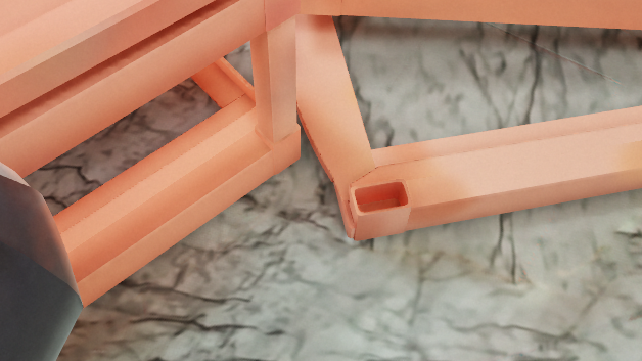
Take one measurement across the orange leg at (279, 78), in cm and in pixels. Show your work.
Physical size ≈ 2.9 cm
Edges: (253, 80), (296, 78)
Size in the image = √((296 − 253)² + (80 − 78)²) = 43 px
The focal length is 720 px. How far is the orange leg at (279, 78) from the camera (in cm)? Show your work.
Depth = focal length × physical size ÷ size in the image = 720 × 2.9 ÷ 43 = 48.6 cm
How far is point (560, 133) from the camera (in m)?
0.568
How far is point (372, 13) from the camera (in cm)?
57.4
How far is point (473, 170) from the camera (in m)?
0.532
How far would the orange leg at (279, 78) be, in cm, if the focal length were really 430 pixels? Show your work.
Depth = focal length × physical size ÷ size in the image = 430 × 2.9 ÷ 43 = 29.0 cm
